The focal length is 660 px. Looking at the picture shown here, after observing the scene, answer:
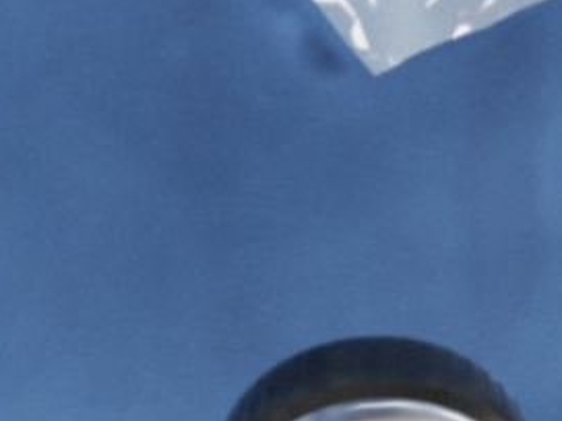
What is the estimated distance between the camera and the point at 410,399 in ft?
0.310

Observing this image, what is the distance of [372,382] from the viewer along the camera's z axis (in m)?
0.094

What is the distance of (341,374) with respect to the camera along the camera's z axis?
3.78 inches

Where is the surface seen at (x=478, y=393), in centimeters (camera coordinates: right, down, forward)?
(2.9, 2.7, 9.5)

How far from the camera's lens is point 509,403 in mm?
99

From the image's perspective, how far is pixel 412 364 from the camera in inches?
3.82

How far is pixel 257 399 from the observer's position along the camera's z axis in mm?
102

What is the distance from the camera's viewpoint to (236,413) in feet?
0.342

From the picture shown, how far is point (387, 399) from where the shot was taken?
95 millimetres

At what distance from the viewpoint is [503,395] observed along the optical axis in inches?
3.98

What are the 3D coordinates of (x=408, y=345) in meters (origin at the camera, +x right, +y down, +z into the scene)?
(0.020, 0.021, 0.102)

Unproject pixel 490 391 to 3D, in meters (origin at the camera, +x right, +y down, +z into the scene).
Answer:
(0.032, 0.028, 0.098)

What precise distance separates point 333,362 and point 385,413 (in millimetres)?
11
